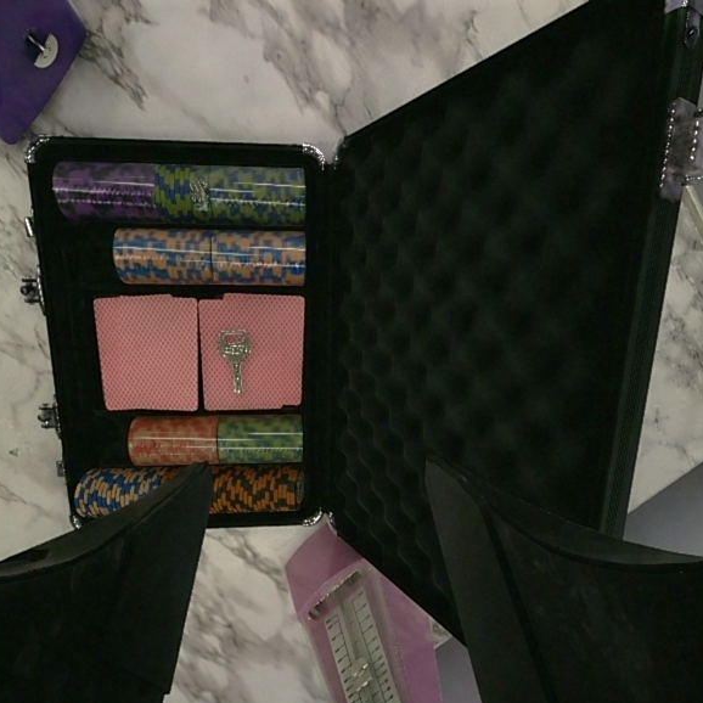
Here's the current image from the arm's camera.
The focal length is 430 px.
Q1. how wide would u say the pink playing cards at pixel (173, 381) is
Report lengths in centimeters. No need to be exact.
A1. Around 6 centimeters, I'd say.

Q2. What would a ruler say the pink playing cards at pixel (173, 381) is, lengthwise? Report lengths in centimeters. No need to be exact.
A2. About 9 centimeters, I think.

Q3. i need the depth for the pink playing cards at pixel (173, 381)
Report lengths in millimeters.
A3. Its depth is about 340 millimeters.

